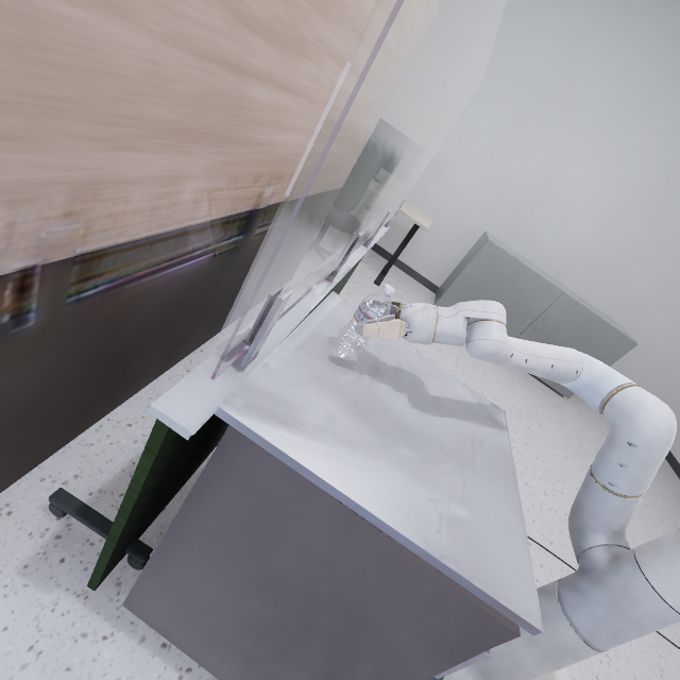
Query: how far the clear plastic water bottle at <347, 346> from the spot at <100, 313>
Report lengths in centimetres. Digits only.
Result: 64.7
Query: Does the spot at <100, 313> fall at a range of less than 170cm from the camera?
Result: Yes.
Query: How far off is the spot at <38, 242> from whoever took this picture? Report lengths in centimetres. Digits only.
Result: 65.7
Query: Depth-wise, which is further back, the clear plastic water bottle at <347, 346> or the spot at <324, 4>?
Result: spot at <324, 4>
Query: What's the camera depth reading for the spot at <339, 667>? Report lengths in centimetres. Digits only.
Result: 76.1
